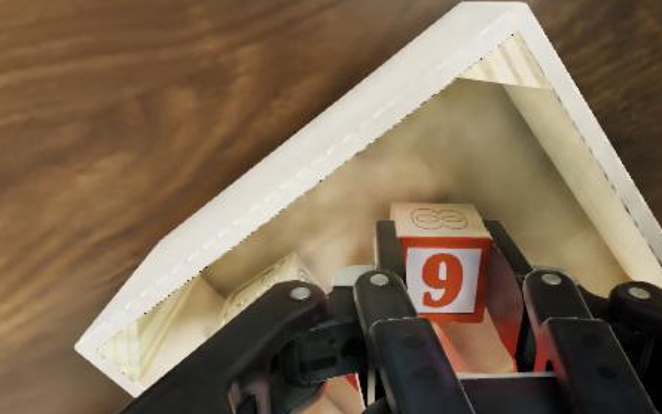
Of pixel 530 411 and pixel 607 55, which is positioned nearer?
pixel 530 411

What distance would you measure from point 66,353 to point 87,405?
0.086 feet

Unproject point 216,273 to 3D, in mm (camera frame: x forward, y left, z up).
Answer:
(188, 40, -24)

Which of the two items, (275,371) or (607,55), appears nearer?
(275,371)

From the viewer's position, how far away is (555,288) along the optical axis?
11.6cm

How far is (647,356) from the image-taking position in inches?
4.47

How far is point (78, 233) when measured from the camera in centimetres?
19.0

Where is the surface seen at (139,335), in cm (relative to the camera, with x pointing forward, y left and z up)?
(13.2, 4.7, -3.2)

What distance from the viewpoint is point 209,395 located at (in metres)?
0.087

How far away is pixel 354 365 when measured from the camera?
0.395ft

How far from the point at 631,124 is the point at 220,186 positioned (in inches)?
5.53

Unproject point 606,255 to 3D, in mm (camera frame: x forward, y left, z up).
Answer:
(179, -100, -18)

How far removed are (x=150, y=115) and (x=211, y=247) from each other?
0.072 metres

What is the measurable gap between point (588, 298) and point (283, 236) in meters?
0.100

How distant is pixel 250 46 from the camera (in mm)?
164

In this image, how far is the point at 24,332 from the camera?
206 millimetres

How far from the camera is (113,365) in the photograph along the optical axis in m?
0.134

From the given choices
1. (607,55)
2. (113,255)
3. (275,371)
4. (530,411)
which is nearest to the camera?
(530,411)

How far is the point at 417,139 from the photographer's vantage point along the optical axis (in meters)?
0.167

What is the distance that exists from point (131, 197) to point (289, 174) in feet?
0.287

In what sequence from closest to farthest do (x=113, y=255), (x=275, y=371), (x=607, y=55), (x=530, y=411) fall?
1. (x=530, y=411)
2. (x=275, y=371)
3. (x=607, y=55)
4. (x=113, y=255)

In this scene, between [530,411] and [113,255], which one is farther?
[113,255]

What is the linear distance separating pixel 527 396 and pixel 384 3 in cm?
11.9
